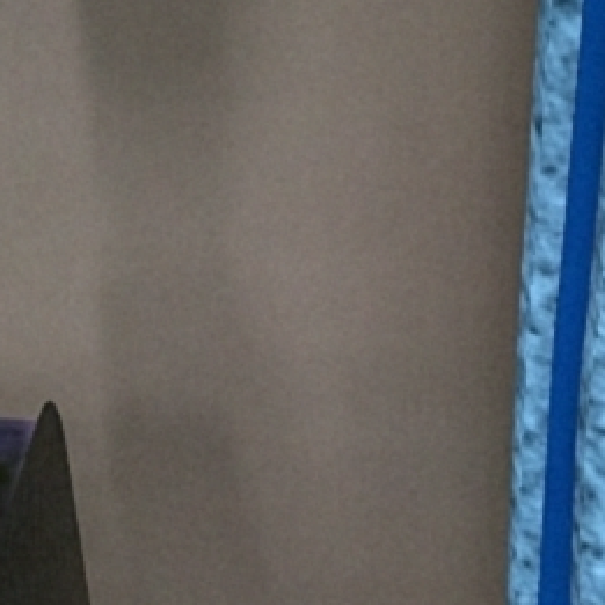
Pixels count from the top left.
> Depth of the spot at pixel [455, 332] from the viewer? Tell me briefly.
Maybe 11 centimeters.
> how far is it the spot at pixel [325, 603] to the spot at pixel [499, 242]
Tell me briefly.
Estimated: 3 centimeters.
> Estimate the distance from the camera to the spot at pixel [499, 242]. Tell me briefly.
10 centimeters from the camera.
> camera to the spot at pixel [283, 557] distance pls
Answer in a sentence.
I'd say 12 centimeters.
